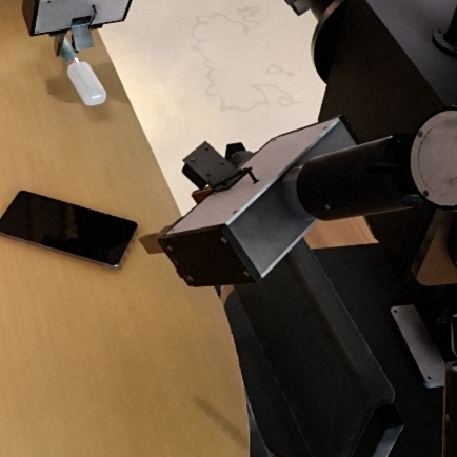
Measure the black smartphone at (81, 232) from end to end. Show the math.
Real size ≈ 16.1 cm
Endpoints: (5, 211), (128, 246)
Size in pixels = √((128 - 5)² + (246 - 211)²) = 128 px
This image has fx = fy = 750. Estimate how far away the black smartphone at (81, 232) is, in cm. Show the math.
Distance = focal length × real size / size in pixels = 750 × 16.1 / 128 = 94.3 cm
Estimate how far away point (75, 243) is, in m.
0.898
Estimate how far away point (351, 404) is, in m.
0.778
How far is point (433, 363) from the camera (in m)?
1.358
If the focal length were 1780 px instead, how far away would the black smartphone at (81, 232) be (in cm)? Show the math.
Distance = focal length × real size / size in pixels = 1780 × 16.1 / 128 = 223.9 cm
